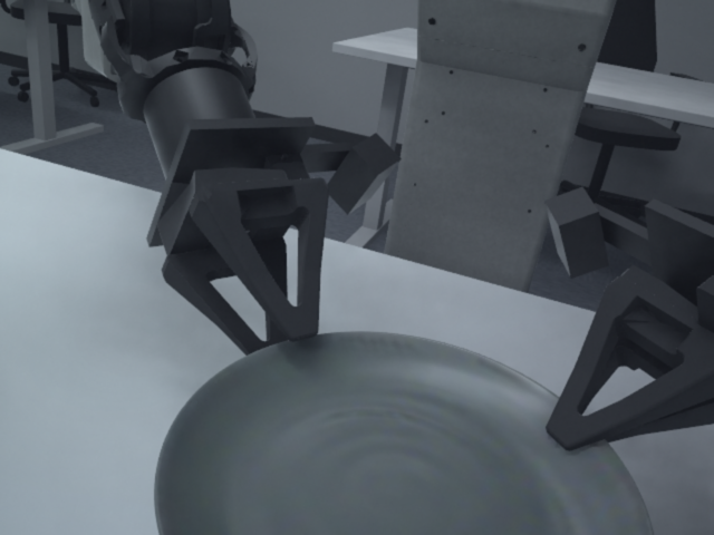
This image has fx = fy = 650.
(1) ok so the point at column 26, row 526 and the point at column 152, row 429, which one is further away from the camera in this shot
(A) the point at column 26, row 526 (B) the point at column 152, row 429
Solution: (B) the point at column 152, row 429
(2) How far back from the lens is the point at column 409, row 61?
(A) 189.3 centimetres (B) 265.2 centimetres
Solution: (A) 189.3 centimetres
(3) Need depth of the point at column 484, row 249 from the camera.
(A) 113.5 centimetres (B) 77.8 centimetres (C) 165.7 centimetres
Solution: (B) 77.8 centimetres
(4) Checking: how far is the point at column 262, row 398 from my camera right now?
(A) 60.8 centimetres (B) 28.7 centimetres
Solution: (B) 28.7 centimetres
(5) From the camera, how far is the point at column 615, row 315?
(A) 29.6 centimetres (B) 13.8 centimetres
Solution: (A) 29.6 centimetres
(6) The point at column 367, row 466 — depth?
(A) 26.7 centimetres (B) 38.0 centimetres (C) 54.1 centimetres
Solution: (A) 26.7 centimetres
